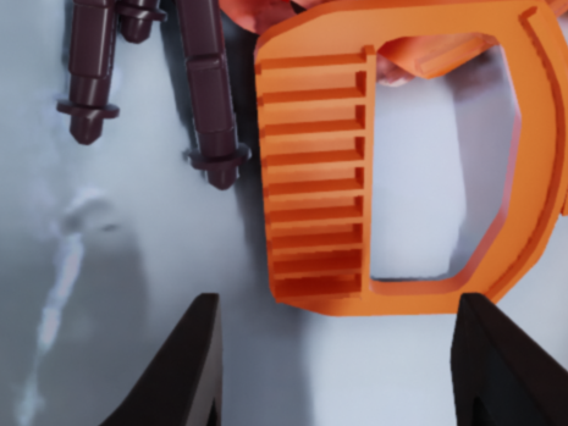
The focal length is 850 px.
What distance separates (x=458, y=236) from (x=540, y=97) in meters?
0.04

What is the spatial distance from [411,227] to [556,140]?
3.6 centimetres

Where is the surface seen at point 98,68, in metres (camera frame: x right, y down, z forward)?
(-0.033, -0.026, 0.151)

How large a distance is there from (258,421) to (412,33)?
92 millimetres

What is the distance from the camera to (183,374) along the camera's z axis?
0.10 metres

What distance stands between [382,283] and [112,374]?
6.0 cm

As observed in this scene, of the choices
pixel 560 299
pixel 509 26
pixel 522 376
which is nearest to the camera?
pixel 522 376

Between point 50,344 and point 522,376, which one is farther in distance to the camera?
point 50,344

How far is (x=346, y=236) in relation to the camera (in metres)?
0.16

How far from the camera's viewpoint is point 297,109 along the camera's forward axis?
0.14 m

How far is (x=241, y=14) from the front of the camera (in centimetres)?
15.5

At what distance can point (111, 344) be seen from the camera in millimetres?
177

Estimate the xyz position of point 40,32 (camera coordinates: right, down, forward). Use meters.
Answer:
(-0.045, -0.034, 0.158)

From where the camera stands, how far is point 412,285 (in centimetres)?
17.2

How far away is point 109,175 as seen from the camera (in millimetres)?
166

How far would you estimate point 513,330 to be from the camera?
4.24 inches

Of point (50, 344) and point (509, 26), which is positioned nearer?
point (509, 26)
